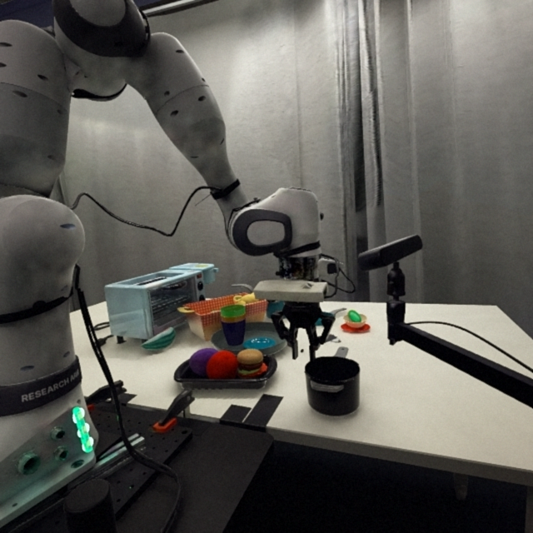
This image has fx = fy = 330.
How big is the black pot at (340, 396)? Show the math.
Physical size ≈ 13.2 cm
Edge pixels: (330, 356), (337, 416)
Apparent size = sqrt((337 - 330)^2 + (416 - 356)^2) = 60 px
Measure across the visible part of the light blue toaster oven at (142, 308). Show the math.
Physical size ≈ 35.9 cm
Edge pixels: (108, 318), (204, 292)
Apparent size = sqrt((204 - 108)^2 + (318 - 292)^2) = 99 px
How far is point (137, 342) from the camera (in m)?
1.15
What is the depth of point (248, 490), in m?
0.48
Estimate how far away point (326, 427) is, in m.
0.63
